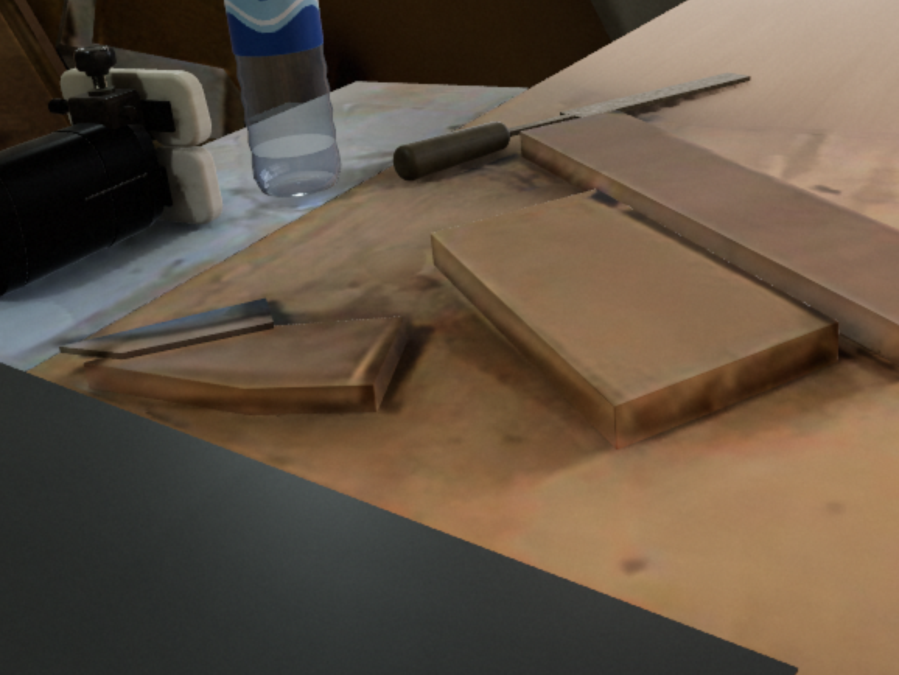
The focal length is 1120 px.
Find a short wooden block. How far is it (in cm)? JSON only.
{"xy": [647, 308], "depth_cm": 49.9}
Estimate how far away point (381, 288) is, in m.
0.594
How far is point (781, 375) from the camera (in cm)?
46.3
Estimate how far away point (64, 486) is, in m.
0.385
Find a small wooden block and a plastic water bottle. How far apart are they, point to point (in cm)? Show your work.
Small wooden block: pixel (167, 355), depth ≈ 50.5 cm
Plastic water bottle: pixel (274, 19), depth ≈ 70.3 cm
Offset across the image ≈ 18.5 cm
Depth offset = 70.3 − 50.5 = 19.8 cm
Total distance = √(offset across the image² + depth offset²) = √(18.5² + 19.8²) = 27.1 cm
